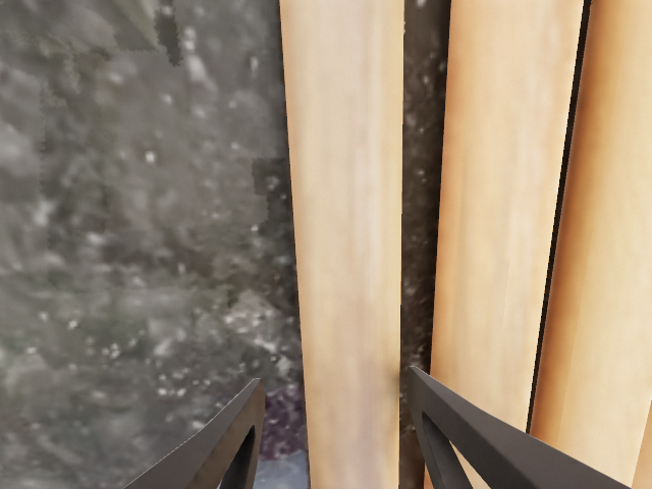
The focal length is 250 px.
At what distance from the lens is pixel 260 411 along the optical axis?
92mm

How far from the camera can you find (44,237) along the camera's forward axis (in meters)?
0.092

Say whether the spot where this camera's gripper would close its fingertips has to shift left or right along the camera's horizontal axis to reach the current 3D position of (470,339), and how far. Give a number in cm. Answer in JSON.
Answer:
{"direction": "right", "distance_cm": 5.2}

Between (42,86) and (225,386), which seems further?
(225,386)

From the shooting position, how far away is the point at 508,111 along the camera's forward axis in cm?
7.8

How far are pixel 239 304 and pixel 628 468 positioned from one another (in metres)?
0.194

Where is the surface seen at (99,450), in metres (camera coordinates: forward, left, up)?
(0.113, 0.101, -0.092)

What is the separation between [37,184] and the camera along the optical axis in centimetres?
8.9

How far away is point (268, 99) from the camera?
0.315 feet

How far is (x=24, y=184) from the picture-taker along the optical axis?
3.47 inches

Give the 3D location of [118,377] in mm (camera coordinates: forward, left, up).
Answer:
(108, 88, -57)

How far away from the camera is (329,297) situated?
78 millimetres

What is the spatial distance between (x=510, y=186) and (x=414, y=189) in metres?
0.038

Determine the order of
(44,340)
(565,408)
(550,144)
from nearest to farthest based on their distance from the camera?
(550,144) < (44,340) < (565,408)

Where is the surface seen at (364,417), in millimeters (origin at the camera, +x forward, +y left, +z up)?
(86, -13, -59)

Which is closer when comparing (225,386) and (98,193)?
(98,193)

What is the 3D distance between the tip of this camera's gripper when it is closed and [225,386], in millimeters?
55

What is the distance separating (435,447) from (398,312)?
41 mm

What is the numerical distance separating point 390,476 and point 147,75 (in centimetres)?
17.2

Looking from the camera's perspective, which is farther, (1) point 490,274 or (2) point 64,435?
(2) point 64,435

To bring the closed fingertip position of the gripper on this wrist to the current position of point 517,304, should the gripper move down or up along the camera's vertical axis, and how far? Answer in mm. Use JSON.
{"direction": "up", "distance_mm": 34}

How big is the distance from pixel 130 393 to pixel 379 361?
0.110m

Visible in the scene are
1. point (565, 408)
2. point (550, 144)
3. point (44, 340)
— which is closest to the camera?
point (550, 144)

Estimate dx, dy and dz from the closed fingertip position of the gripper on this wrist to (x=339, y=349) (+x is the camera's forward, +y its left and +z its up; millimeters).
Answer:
(-17, -1, 21)

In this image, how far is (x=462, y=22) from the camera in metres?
0.084

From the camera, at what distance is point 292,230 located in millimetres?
108

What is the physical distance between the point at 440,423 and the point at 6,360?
15.9 centimetres
